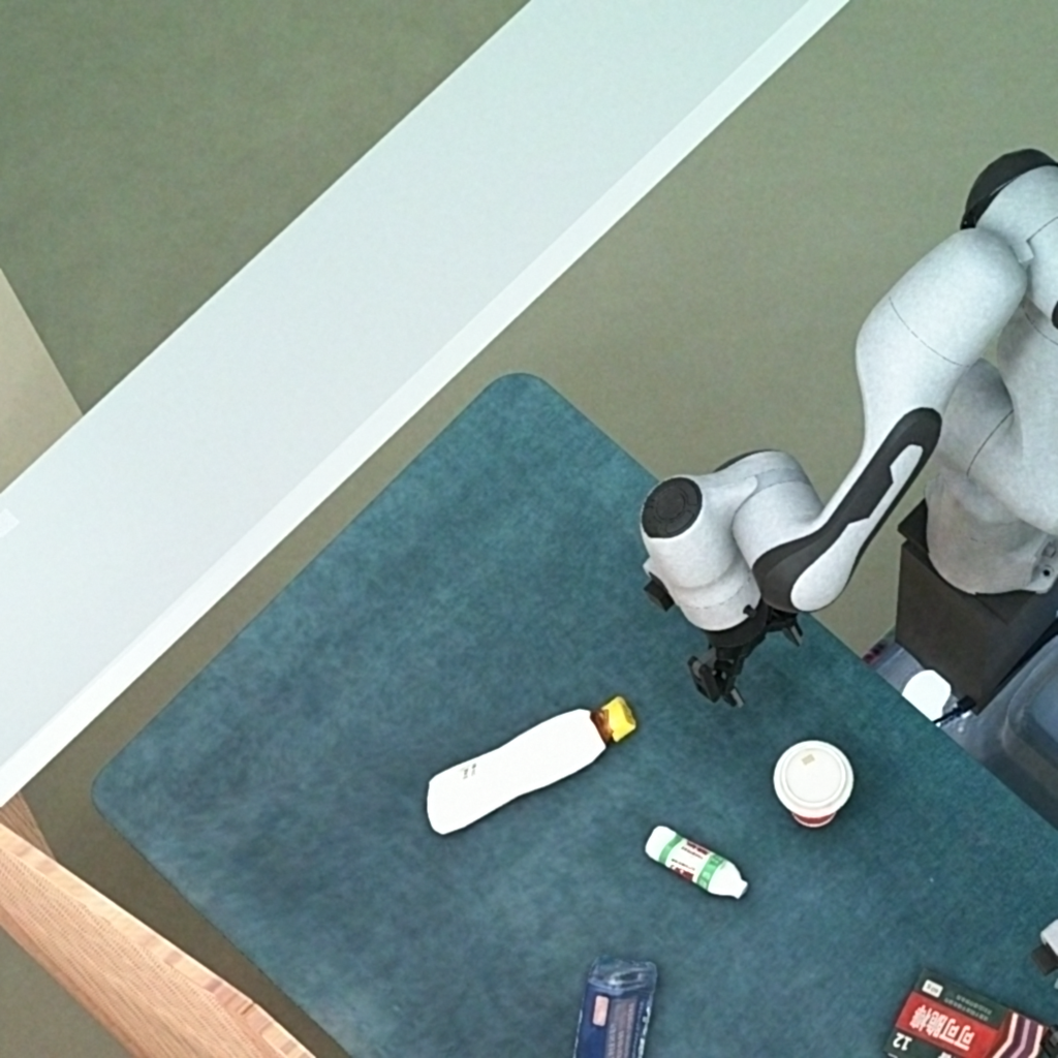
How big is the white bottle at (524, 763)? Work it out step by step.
True size ~ 23.0 cm
Edge pixels: (428, 812), (609, 722)
Apparent size = sqrt((609 - 428)**2 + (812 - 722)**2) = 202 px
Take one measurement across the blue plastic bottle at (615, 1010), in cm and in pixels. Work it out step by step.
True size ~ 7.6 cm
Edge pixels: (581, 1004), (649, 1016)
Apparent size = sqrt((649 - 581)**2 + (1016 - 1004)**2) = 69 px
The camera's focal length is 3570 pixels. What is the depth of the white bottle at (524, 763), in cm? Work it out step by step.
Distance from the camera = focal length * true size / apparent size = 3570 * 23.0 / 202 = 406.5 cm
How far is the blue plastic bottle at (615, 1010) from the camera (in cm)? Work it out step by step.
Distance from the camera = focal length * true size / apparent size = 3570 * 7.6 / 69 = 393.2 cm
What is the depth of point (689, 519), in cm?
356.8
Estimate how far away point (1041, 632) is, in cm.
442.2
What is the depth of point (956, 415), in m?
3.769
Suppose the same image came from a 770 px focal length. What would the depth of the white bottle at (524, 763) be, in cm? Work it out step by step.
Distance from the camera = focal length * true size / apparent size = 770 * 23.0 / 202 = 87.7 cm
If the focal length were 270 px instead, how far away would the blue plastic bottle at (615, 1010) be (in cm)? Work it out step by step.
Distance from the camera = focal length * true size / apparent size = 270 * 7.6 / 69 = 29.7 cm
